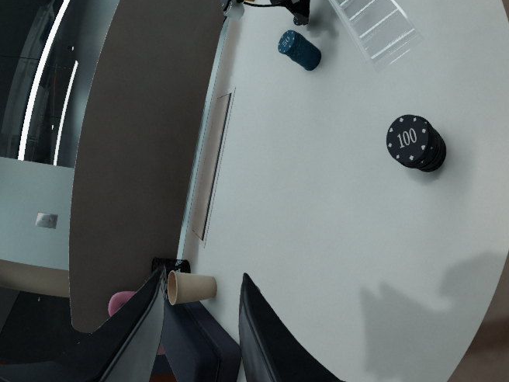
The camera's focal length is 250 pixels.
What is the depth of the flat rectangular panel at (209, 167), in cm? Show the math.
Real size ≈ 37.0 cm
Opposite edges: (196, 234), (223, 96)
Size in pixels = sqrt((223 - 196)^2 + (234 - 96)^2) = 141 px
Distance = focal length * real size / size in pixels = 250 * 37.0 / 141 = 65.6 cm
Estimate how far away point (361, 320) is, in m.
0.212
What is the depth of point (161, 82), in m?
0.637
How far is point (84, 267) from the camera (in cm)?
61.7
